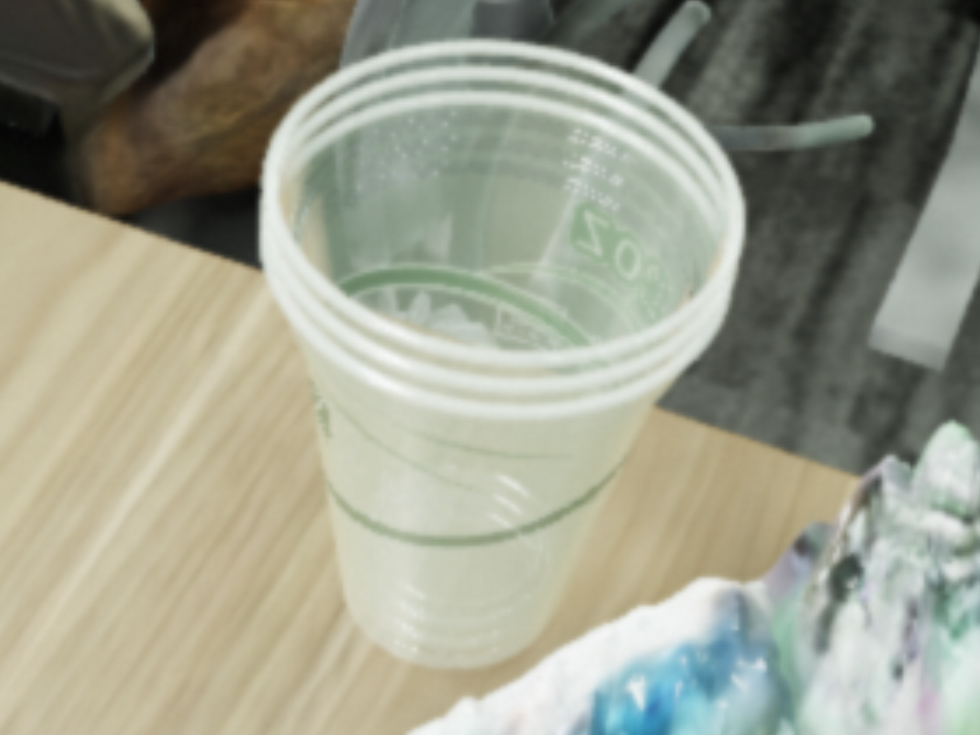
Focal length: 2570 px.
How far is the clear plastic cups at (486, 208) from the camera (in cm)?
50.7
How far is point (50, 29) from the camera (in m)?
1.212
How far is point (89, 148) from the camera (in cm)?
140.8
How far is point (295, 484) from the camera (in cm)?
60.4
